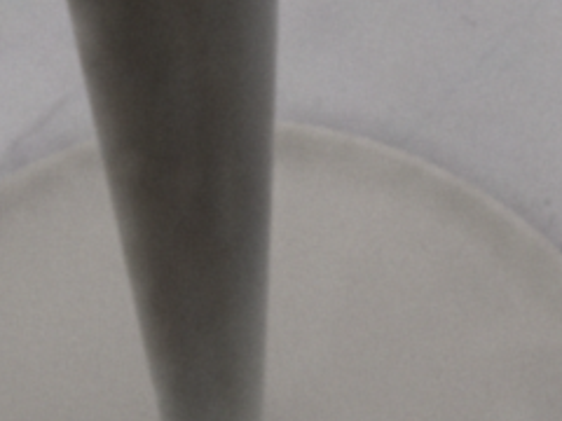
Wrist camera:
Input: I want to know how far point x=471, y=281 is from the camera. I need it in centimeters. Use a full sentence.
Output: Looking through the camera, point x=471, y=281 is about 25.7 centimeters away.
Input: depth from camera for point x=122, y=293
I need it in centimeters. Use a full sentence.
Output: From the viewpoint of this photo, point x=122, y=293 is 25.3 centimeters away.
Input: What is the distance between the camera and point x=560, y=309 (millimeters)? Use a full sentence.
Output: The range from the camera to point x=560, y=309 is 253 millimeters.
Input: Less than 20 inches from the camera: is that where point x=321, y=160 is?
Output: Yes
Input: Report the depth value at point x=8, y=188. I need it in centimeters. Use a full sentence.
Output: In camera coordinates, point x=8, y=188 has a depth of 26.5 centimeters.
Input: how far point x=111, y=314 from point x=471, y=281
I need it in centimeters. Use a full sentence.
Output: Point x=111, y=314 and point x=471, y=281 are 9.0 centimeters apart.
